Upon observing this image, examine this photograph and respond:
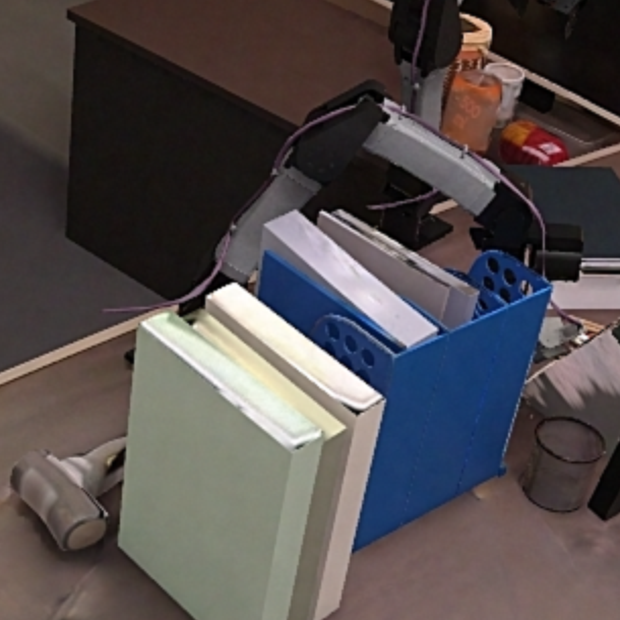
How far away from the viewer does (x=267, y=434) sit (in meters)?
1.373

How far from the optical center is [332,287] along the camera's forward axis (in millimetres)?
1620

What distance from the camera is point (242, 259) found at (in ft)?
6.183

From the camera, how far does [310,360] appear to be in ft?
4.887

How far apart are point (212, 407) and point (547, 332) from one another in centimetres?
57.5

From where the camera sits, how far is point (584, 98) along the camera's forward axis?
2.932 m

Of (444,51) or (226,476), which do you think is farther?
(444,51)

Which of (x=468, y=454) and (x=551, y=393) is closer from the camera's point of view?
(x=468, y=454)

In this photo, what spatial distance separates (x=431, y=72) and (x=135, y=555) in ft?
2.838

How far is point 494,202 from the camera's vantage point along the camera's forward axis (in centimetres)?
179.1

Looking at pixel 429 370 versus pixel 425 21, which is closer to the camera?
pixel 429 370

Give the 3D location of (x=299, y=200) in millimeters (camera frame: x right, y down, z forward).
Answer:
(-13, -142, 1827)

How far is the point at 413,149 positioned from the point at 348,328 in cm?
30.4

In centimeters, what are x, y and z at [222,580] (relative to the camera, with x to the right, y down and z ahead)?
(-9.5, 29.4, 151.8)

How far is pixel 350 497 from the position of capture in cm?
151.0

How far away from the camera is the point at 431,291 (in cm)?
163.2

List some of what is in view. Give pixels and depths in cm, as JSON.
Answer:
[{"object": "blue file crate", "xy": [458, 425], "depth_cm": 172.5}, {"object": "white binder", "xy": [257, 320], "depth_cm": 153.5}, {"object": "light green file box", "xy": [198, 478], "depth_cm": 148.8}]

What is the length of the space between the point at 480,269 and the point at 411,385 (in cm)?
25.3
